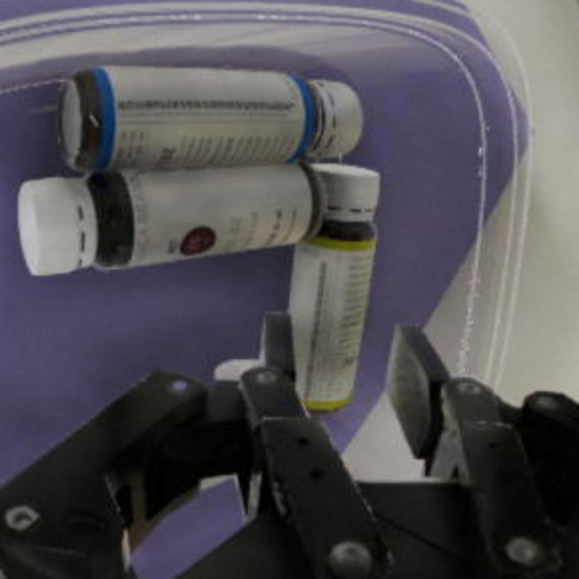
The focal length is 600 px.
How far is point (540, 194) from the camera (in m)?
0.269
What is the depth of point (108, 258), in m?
0.131
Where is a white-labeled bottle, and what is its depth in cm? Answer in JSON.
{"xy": [292, 190], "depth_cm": 15.0}
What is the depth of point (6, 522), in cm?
7.8
